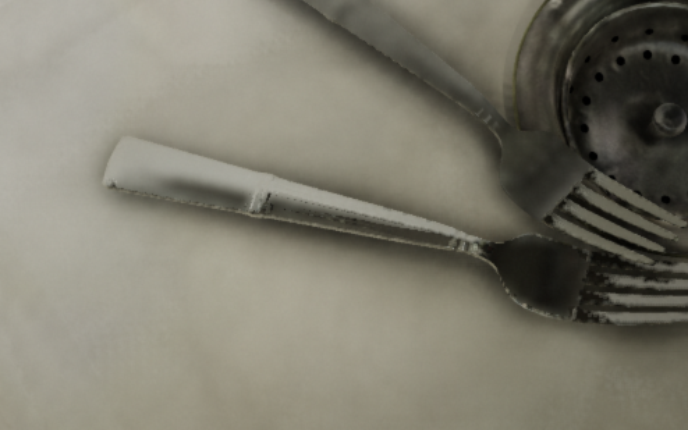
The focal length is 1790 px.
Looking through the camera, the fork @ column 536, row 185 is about 0.58 m away.
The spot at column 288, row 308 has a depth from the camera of 0.57 m.
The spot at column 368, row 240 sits 0.58 m from the camera.
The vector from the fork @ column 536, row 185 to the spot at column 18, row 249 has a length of 0.17 m.
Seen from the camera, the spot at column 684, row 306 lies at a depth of 0.57 m.
